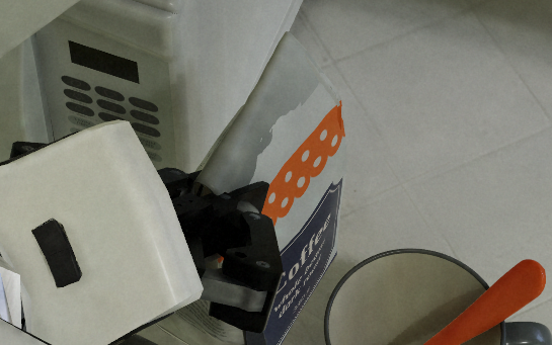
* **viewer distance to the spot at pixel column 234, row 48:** 0.875 m
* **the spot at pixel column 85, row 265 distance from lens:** 0.471 m
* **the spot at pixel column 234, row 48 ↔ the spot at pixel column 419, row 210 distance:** 0.186 m
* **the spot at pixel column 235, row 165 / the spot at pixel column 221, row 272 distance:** 0.073 m
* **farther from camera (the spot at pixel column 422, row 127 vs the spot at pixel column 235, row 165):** the spot at pixel column 422, row 127
